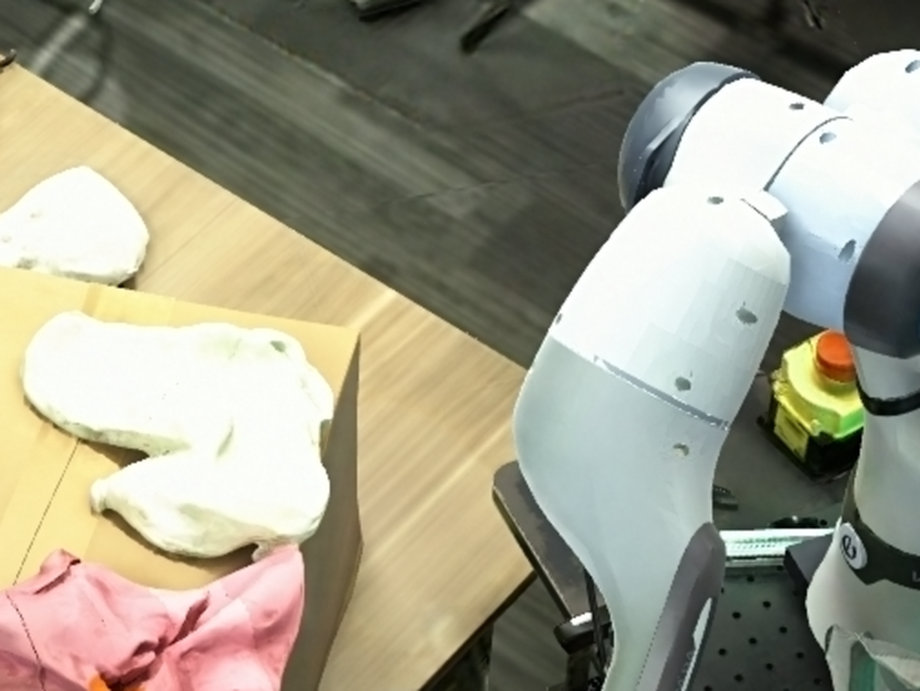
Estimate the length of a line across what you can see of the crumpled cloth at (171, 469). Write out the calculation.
Actual size ≈ 17.1 cm
Edges: (166, 550), (182, 328)
Apparent size = sqrt((182 - 166)^2 + (550 - 328)^2) = 223 px
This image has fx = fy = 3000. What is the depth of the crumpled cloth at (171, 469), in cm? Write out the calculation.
Depth = focal length * actual size / apparent size = 3000 * 17.1 / 223 = 230.0 cm
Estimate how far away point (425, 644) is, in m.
2.431
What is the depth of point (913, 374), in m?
1.981
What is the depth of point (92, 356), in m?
2.241
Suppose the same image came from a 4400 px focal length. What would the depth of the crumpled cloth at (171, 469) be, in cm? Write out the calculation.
Depth = focal length * actual size / apparent size = 4400 * 17.1 / 223 = 337.4 cm
